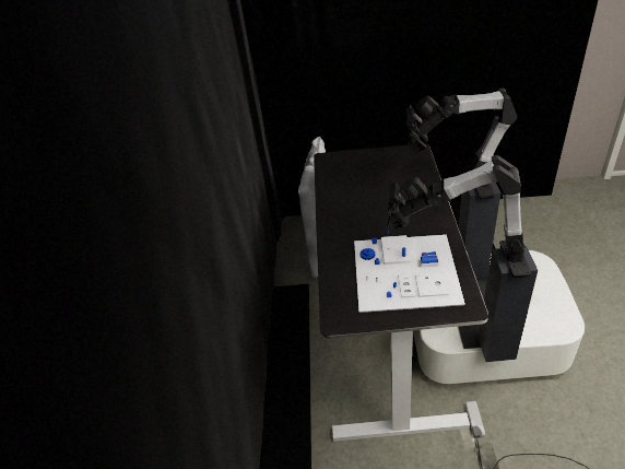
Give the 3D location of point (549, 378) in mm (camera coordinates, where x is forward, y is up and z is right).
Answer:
(2554, -725, 1188)

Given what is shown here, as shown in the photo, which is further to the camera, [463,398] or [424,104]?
[463,398]

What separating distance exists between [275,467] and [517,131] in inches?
96.31

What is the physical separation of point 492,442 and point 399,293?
0.981m

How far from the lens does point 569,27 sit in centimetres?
286.2

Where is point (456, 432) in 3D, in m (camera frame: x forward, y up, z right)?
(2.407, -0.925, 0.672)

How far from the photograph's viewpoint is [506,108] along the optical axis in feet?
6.841

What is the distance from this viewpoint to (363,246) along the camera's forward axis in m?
2.150

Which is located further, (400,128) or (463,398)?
(400,128)

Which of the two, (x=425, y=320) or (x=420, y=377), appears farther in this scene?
(x=420, y=377)

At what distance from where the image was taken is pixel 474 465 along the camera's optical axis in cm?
228.3

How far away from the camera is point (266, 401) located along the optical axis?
263.3 centimetres

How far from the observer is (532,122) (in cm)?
325.4

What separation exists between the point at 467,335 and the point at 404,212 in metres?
0.867

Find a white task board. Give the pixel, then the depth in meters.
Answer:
(426, 292), 1.911 meters

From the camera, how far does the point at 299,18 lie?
112.73 inches

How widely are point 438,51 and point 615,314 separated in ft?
5.846

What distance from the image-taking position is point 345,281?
2020 millimetres
